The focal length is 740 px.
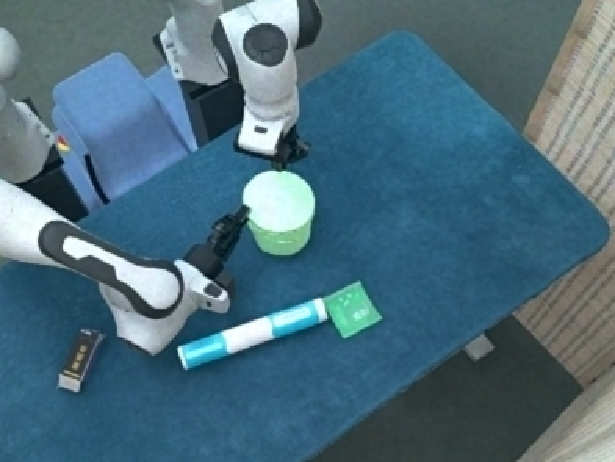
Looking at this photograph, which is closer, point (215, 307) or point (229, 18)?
point (229, 18)

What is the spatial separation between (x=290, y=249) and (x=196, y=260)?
0.249 meters

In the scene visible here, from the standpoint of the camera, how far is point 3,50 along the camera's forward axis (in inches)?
53.04

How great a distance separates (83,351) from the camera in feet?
4.744

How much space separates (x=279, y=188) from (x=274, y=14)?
402mm

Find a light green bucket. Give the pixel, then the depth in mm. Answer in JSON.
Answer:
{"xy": [273, 243], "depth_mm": 1505}

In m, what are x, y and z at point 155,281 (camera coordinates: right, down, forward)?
(-0.246, 0.081, 1.192)

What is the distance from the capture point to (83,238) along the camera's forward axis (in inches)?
44.91

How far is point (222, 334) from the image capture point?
1443 mm

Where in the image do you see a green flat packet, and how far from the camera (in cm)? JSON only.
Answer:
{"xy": [346, 309], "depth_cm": 150.0}

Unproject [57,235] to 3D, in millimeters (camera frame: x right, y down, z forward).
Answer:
(-383, 7, 1120)

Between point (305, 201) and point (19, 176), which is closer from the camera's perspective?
point (305, 201)

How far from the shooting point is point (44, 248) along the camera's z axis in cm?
111.4

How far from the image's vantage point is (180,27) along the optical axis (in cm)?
162.3

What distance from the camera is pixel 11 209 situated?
1.108 meters

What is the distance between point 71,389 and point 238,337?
33.9 cm

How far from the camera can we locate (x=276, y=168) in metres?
1.404

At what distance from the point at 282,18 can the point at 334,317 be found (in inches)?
23.86

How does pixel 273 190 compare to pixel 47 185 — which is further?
pixel 47 185
